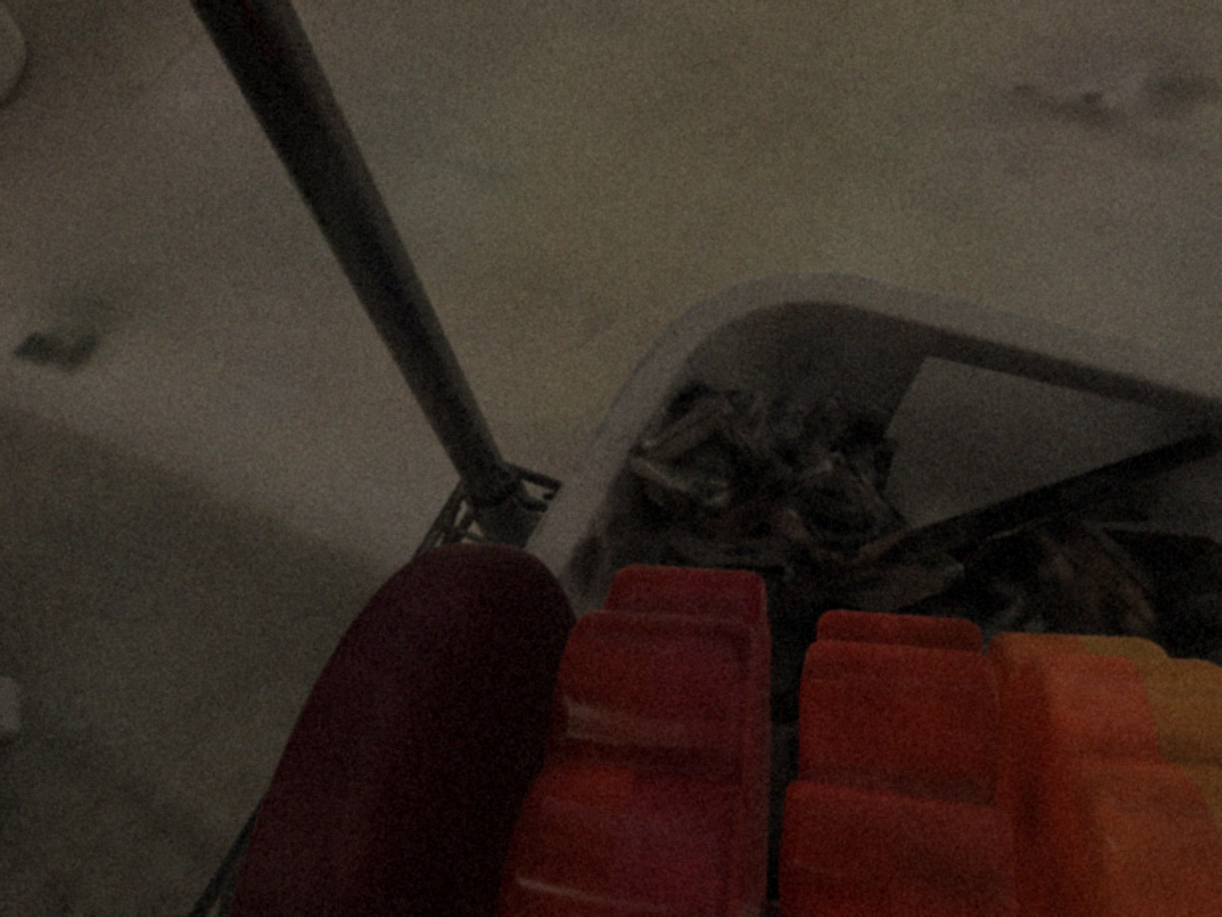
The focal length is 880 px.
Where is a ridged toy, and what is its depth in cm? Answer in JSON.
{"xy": [895, 831], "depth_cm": 12.0}
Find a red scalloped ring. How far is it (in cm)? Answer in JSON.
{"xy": [651, 784], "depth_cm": 12.7}
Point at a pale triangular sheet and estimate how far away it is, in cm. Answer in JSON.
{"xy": [968, 452], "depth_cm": 25.3}
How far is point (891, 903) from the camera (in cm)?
11.6
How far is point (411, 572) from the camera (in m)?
0.16
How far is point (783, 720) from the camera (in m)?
0.28
